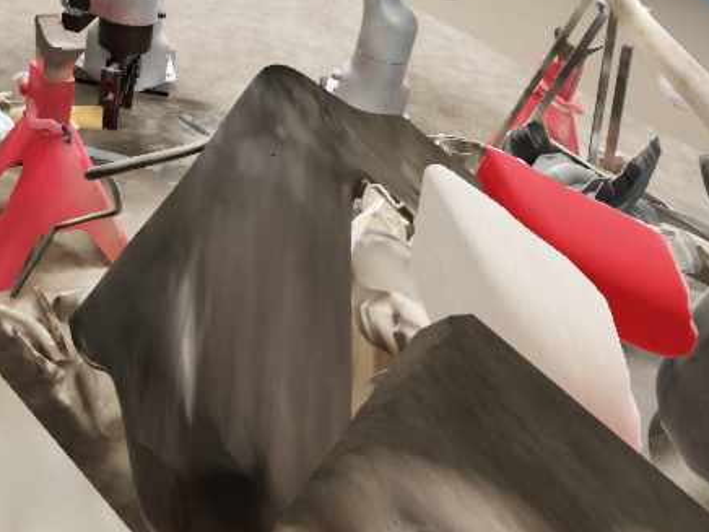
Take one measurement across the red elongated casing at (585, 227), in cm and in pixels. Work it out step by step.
Physical size ≈ 15.8 cm
Edge pixels: (525, 162), (695, 345)
Size in pixels = √((695 − 525)² + (345 − 162)²) = 250 px
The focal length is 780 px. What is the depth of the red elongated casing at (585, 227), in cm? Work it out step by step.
Distance from the camera = focal length × physical size ÷ size in pixels = 780 × 15.8 ÷ 250 = 49.3 cm
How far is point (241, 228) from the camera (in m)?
0.750
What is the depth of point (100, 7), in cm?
108.6
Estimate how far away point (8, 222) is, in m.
0.948
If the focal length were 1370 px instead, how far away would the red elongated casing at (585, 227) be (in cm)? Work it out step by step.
Distance from the camera = focal length × physical size ÷ size in pixels = 1370 × 15.8 ÷ 250 = 86.6 cm
